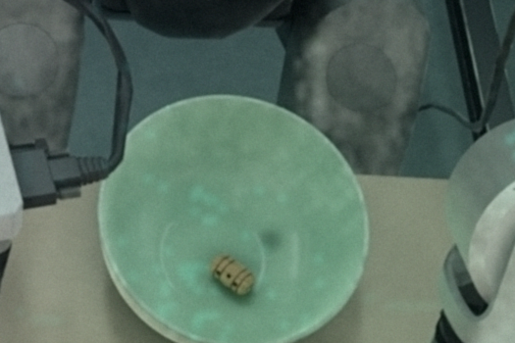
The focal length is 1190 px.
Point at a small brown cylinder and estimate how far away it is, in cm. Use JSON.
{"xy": [234, 275], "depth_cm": 59.1}
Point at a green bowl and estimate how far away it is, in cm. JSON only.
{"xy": [305, 266], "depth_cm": 60.1}
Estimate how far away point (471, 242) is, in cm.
36.1
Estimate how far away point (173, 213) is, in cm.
61.1
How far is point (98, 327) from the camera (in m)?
0.592
